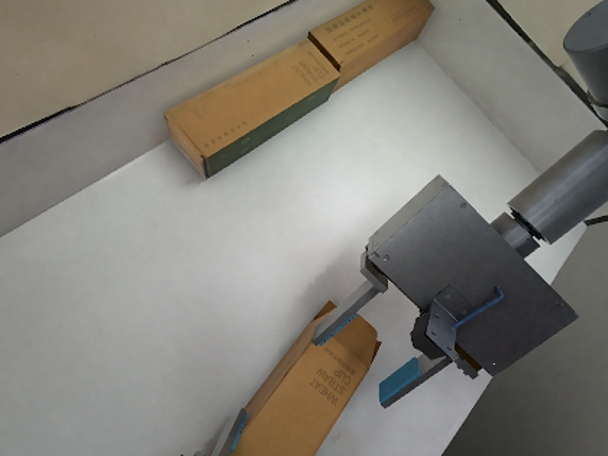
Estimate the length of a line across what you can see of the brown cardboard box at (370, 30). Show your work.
Physical size: about 9.2 cm
Opposite edges: (355, 7), (387, 57)
Apparent size = sqrt((387 - 355)^2 + (57 - 7)^2) = 59 px
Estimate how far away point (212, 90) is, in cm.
39.4
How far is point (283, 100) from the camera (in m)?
0.416
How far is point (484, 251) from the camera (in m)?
0.257
